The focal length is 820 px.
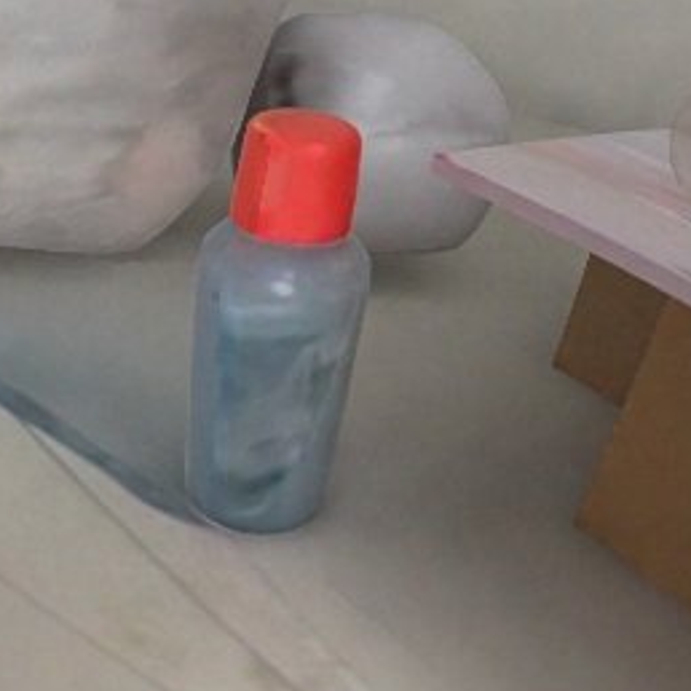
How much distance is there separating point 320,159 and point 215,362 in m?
0.204

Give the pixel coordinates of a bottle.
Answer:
[253, 440]

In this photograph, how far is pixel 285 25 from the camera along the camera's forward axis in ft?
3.857

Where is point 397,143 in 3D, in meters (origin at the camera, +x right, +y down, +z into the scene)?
(0.072, -0.289, 1.154)

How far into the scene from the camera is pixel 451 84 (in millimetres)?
1170

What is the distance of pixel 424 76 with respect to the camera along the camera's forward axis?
1.156m

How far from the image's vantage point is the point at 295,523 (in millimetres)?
824

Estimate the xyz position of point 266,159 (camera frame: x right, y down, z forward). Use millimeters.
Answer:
(-62, -147, 638)

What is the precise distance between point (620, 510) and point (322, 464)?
32.9cm

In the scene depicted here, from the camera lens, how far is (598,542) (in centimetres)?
87.8

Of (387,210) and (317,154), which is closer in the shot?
(317,154)

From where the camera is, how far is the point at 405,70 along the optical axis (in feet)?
3.773

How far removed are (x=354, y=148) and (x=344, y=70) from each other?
0.541 meters

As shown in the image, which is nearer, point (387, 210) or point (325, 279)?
point (325, 279)

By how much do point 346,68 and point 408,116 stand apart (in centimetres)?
11.2

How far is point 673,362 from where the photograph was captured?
2.487 feet

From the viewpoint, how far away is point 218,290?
684 millimetres
